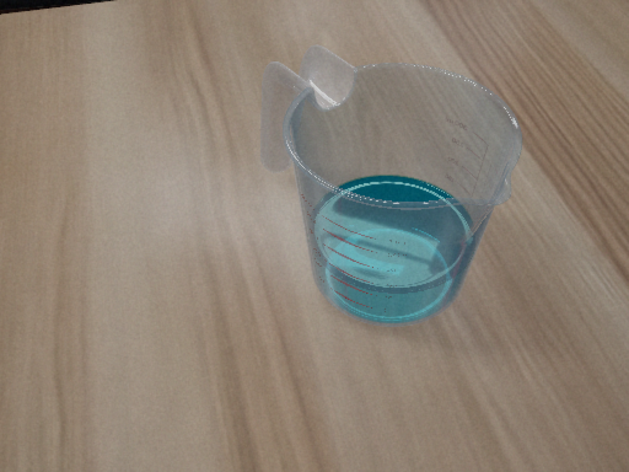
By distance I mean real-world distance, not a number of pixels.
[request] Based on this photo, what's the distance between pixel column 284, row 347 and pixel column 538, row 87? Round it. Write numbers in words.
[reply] twenty-six centimetres
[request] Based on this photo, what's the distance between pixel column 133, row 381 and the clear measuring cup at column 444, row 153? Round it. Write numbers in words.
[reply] seventeen centimetres
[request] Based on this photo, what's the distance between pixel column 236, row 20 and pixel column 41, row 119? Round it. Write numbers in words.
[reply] sixteen centimetres
